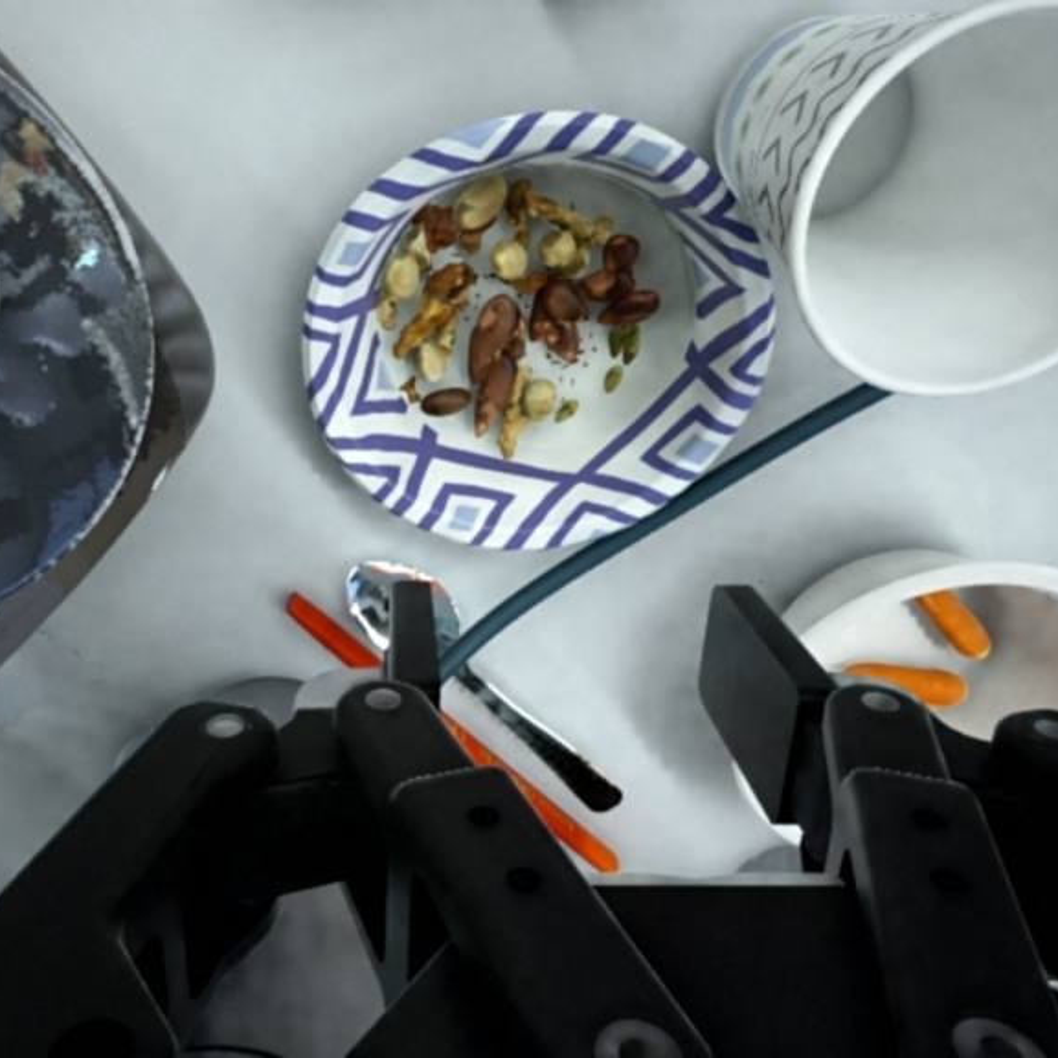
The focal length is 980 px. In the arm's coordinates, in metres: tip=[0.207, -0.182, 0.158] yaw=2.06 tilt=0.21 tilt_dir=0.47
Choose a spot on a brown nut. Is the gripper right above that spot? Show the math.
Brown nut: at (491, 340)
Spot straight below the gripper: (484, 267)
Offset right in the image ≈ 0.003 m
Offset up in the image ≈ -0.021 m
Image right, in the arm's axes = (cos(yaw), sin(yaw)) = (cos(2.06), sin(2.06)) = (-0.470, 0.883)
Image up, in the arm's axes = (-sin(yaw), cos(yaw)) = (-0.883, -0.470)
Move = offset right × image right + offset up × image up = 0.003 × (-0.470, 0.883) + (-0.021) × (-0.883, -0.470) = (0.017, 0.013) m
New position = tip + move = (0.207, -0.182) + (0.017, 0.013) = (0.224, -0.169) m
Length of the move = √(0.017² + 0.013²) = 0.021 m
Lined up (within 0.02 m)? 0.021 ≥ 0.02, so no
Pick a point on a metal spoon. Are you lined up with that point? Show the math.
Metal spoon: at (559, 761)
Spot straight below the gripper: (484, 267)
Offset right in the image ≈ 0.049 m
Offset up in the image ≈ -0.229 m
Image right, in the arm's axes = (cos(yaw), sin(yaw)) = (cos(2.06), sin(2.06)) = (-0.470, 0.883)
Image up, in the arm's axes = (-sin(yaw), cos(yaw)) = (-0.883, -0.470)
Move = offset right × image right + offset up × image up = 0.049 × (-0.470, 0.883) + (-0.229) × (-0.883, -0.470) = (0.179, 0.151) m
New position = tip + move = (0.207, -0.182) + (0.179, 0.151) = (0.386, -0.031) m
Length of the move = √(0.179² + 0.151²) = 0.234 m
Lined up (within 0.02 m)? 0.234 ≥ 0.02, so no
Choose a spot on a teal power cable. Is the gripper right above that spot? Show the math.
Teal power cable: at (827, 417)
Spot straight below the gripper: (484, 267)
Offset right in the image ≈ 0.120 m
Offset up in the image ≈ -0.041 m
Image right, in the arm's axes = (cos(yaw), sin(yaw)) = (cos(2.06), sin(2.06)) = (-0.470, 0.883)
Image up, in the arm's axes = (-sin(yaw), cos(yaw)) = (-0.883, -0.470)
Move = offset right × image right + offset up × image up = 0.120 × (-0.470, 0.883) + (-0.041) × (-0.883, -0.470) = (-0.020, 0.125) m
New position = tip + move = (0.207, -0.182) + (-0.020, 0.125) = (0.187, -0.057) m
Length of the move = √((-0.020)² + 0.125²) = 0.127 m
Lined up (within 0.02 m)? 0.127 ≥ 0.02, so no
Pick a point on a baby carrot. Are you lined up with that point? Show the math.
Baby carrot: at (950, 610)
Spot straight below the gripper: (484, 267)
Offset right in the image ≈ 0.200 m
Offset up in the image ≈ -0.133 m
Image right, in the arm's axes = (cos(yaw), sin(yaw)) = (cos(2.06), sin(2.06)) = (-0.470, 0.883)
Image up, in the arm's axes = (-sin(yaw), cos(yaw)) = (-0.883, -0.470)
Move = offset right × image right + offset up × image up = 0.200 × (-0.470, 0.883) + (-0.133) × (-0.883, -0.470) = (0.023, 0.239) m
New position = tip + move = (0.207, -0.182) + (0.023, 0.239) = (0.230, 0.057) m
Length of the move = √(0.023² + 0.239²) = 0.240 m
Lined up (within 0.02 m)? 0.240 ≥ 0.02, so no
